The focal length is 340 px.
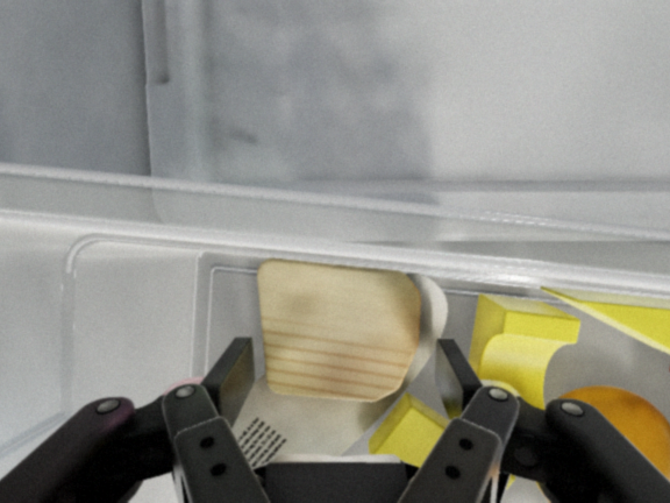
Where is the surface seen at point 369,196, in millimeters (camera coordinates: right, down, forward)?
(15, -23, 138)

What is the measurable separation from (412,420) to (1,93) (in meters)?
0.232

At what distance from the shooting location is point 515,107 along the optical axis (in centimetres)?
13.6

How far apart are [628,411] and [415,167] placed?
0.472ft

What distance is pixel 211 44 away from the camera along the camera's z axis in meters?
0.140

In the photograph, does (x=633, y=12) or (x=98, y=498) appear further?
(x=633, y=12)

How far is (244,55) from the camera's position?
139mm

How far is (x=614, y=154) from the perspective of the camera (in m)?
0.135

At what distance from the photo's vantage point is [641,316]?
122mm

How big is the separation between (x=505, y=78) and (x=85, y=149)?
0.608ft

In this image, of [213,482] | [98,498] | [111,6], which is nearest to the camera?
[213,482]

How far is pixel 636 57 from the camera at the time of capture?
131 mm

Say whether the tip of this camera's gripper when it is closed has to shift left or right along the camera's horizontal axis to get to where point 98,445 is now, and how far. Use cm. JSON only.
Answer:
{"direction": "left", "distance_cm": 6.5}

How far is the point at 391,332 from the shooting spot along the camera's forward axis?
5.74 inches

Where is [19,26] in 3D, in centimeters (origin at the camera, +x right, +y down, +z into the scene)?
(-13.6, -9.8, 15.5)

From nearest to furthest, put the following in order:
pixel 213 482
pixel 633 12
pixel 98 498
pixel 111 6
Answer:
pixel 213 482, pixel 98 498, pixel 633 12, pixel 111 6

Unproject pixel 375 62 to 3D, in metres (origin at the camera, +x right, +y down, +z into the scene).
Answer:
(0.017, -0.077, 0.137)

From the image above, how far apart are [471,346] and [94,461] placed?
0.142m

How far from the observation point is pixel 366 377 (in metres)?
0.148

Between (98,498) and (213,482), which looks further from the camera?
(98,498)

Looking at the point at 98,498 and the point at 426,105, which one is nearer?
the point at 98,498

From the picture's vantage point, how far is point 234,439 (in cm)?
7.9

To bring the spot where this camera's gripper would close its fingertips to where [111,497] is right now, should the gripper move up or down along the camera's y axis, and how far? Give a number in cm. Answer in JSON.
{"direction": "down", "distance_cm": 2.3}

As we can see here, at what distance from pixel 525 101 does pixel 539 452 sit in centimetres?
12.7

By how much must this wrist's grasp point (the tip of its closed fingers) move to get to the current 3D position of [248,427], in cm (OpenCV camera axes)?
(-4.6, 3.9, 0.6)

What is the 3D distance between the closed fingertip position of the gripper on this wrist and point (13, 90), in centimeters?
18.7
